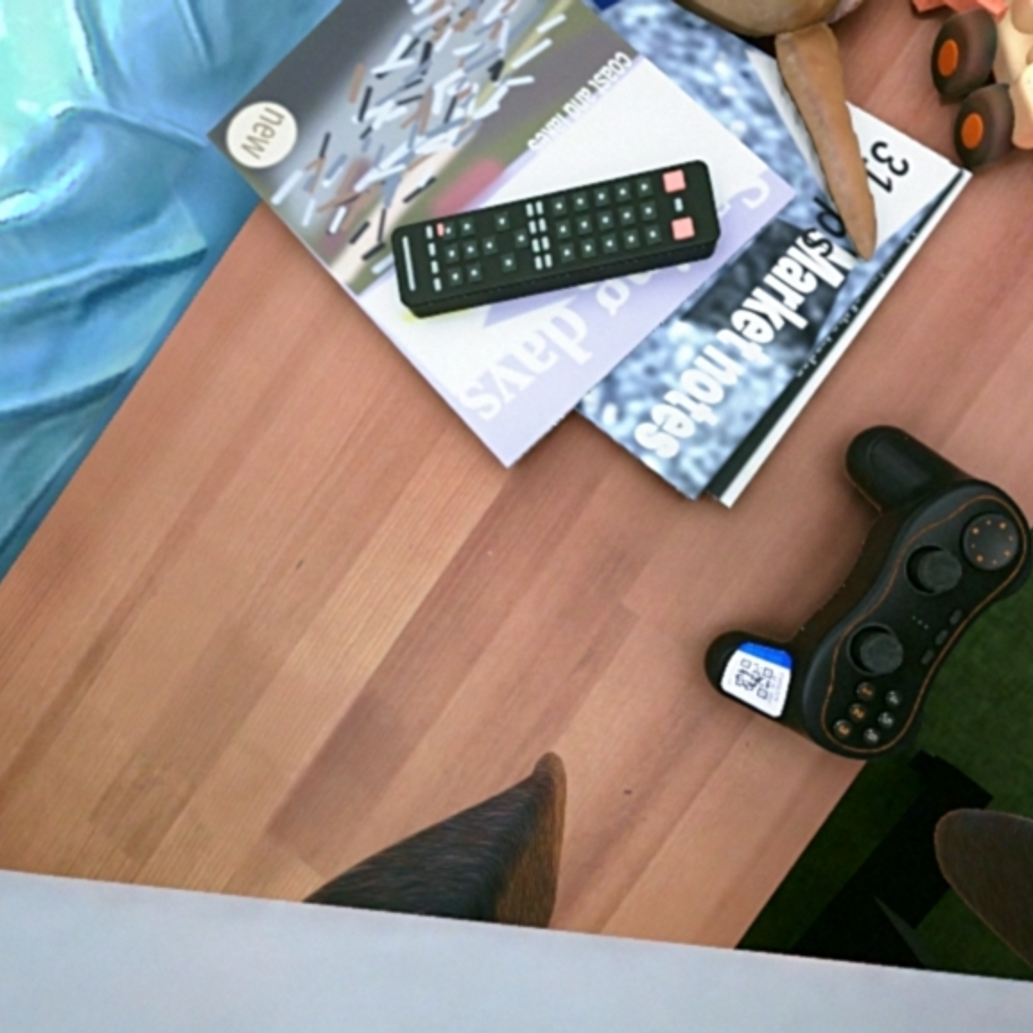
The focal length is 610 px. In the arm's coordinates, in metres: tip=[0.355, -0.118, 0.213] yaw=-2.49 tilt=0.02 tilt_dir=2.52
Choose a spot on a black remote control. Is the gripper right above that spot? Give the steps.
Black remote control: pixel (495, 239)
Going straight down, the gripper lands at: (678, 669)
Gap right in the picture ≈ -0.096 m
Gap up in the picture ≈ 0.213 m
Picture right, in the arm's axes = (cos(yaw), sin(yaw)) = (cos(-2.49), sin(-2.49)) = (-0.795, -0.606)
Picture up, in the arm's axes = (-sin(yaw), cos(yaw)) = (0.606, -0.795)
Move = gap right * picture right + gap up * picture up = -0.096 * (-0.795, -0.606) + 0.213 * (0.606, -0.795) = (0.205, -0.111) m
Goal = tip + move = (0.355, -0.118) + (0.205, -0.111) = (0.560, -0.229) m
Length of the move = sqrt(0.205^2 + (-0.111)^2) = 0.233 m
Lined up (within 0.02 m)? 0.233 >= 0.02, so no
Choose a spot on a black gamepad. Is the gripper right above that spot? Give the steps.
Black gamepad: pixel (856, 689)
Going straight down, the gripper lands at: (678, 669)
Gap right in the picture ≈ 0.071 m
Gap up in the picture ≈ 0.004 m
Picture right, in the arm's axes = (cos(yaw), sin(yaw)) = (cos(-2.49), sin(-2.49)) = (-0.795, -0.606)
Picture up, in the arm's axes = (-sin(yaw), cos(yaw)) = (0.606, -0.795)
Move = gap right * picture right + gap up * picture up = 0.071 * (-0.795, -0.606) + 0.004 * (0.606, -0.795) = (-0.054, -0.046) m
Goal = tip + move = (0.355, -0.118) + (-0.054, -0.046) = (0.301, -0.164) m
Length of the move = sqrt((-0.054)^2 + (-0.046)^2) = 0.071 m
Lined up (within 0.02 m)? 0.071 >= 0.02, so no
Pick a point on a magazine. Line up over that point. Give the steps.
Magazine: pixel (732, 321)
Going straight down, the gripper lands at: (678, 669)
Gap right in the picture ≈ 0.023 m
Gap up in the picture ≈ 0.179 m
Picture right, in the arm's axes = (cos(yaw), sin(yaw)) = (cos(-2.49), sin(-2.49)) = (-0.795, -0.606)
Picture up, in the arm's axes = (-sin(yaw), cos(yaw)) = (0.606, -0.795)
Move = gap right * picture right + gap up * picture up = 0.023 * (-0.795, -0.606) + 0.179 * (0.606, -0.795) = (0.090, -0.156) m
Goal = tip + move = (0.355, -0.118) + (0.090, -0.156) = (0.445, -0.274) m
Length of the move = sqrt(0.090^2 + (-0.156)^2) = 0.180 m
Lined up before moving (within 0.02 m)? 0.180 >= 0.02, so no
